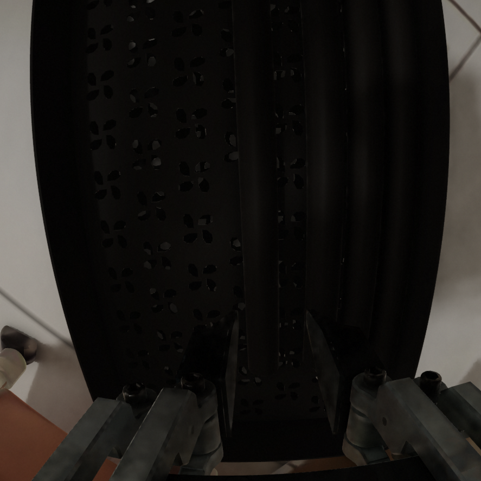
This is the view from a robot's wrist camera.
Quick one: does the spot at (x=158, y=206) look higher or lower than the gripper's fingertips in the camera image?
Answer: The spot at (x=158, y=206) is higher in the camera image.
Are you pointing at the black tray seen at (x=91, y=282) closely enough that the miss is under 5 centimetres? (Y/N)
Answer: N.
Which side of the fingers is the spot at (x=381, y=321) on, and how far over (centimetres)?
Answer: The side-to-side move that centers the gripper on the spot at (x=381, y=321) is 6.5 centimetres to the right.
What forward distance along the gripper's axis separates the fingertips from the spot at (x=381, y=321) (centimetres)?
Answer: Along where the gripper points, the separation between its tips and the spot at (x=381, y=321) is 4.1 centimetres.
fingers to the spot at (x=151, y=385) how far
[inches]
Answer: From the fingertips, the distance to the spot at (x=151, y=385) comes to 6.1 inches.
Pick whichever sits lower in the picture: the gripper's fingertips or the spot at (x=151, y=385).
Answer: The spot at (x=151, y=385) is lower in the picture.
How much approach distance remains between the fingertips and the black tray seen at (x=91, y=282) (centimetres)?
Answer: The forward offset of the black tray seen at (x=91, y=282) from the gripper's fingertips along the gripper's pointing direction is 5.0 centimetres.
